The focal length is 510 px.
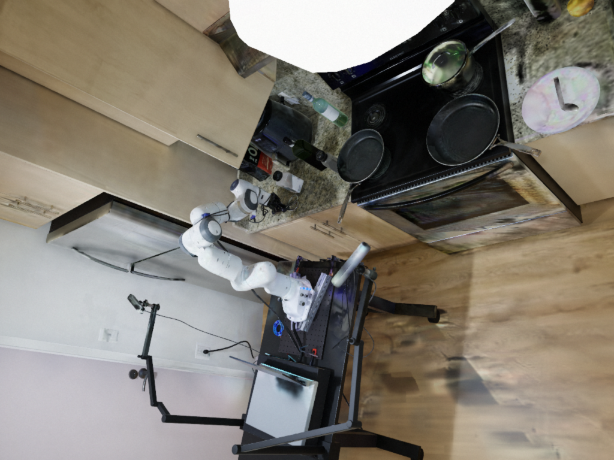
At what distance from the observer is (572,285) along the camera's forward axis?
256.5 centimetres

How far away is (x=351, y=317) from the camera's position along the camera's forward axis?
242.8 centimetres

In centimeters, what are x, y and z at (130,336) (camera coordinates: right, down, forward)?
(-110.5, 67.0, 318.0)

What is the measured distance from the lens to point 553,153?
2.11 metres

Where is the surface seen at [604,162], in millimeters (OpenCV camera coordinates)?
(1264, -289, 2159)

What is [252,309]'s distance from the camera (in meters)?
3.99

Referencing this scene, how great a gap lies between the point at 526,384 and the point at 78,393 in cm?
242.2

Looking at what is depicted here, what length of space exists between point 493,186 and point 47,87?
6.647 ft

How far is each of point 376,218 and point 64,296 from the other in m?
1.84

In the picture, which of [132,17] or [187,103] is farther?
[187,103]

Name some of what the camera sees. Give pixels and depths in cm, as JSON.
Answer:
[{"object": "pot", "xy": [459, 84], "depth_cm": 214.2}, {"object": "light green bottle", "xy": [331, 111], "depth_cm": 260.2}, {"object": "fridge door", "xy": [111, 233], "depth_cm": 266.3}, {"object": "black frying pan", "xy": [469, 129], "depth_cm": 207.8}, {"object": "flat rectangular panel", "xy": [271, 406], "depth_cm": 243.8}]

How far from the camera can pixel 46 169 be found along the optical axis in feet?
7.24

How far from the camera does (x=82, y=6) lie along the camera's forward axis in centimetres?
166.0

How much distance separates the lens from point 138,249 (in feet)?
9.47

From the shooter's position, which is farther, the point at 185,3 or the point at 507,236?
the point at 507,236

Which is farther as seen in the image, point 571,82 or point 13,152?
point 13,152

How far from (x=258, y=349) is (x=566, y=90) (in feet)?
9.31

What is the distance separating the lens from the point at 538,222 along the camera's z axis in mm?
2558
